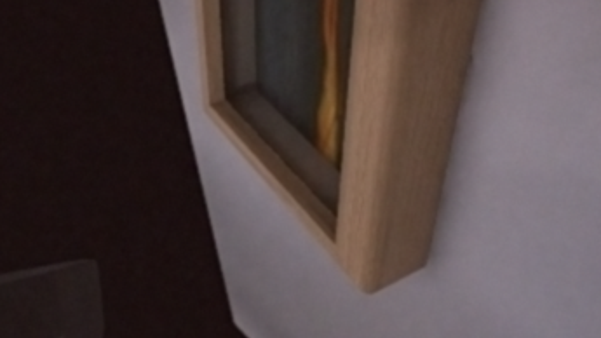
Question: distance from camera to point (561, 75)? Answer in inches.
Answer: 5.9

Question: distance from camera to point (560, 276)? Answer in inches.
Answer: 6.8

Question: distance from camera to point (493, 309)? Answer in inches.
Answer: 8.0

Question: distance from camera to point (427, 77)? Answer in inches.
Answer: 6.6

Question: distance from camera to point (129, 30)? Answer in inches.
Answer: 43.9

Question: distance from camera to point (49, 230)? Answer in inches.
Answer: 44.5

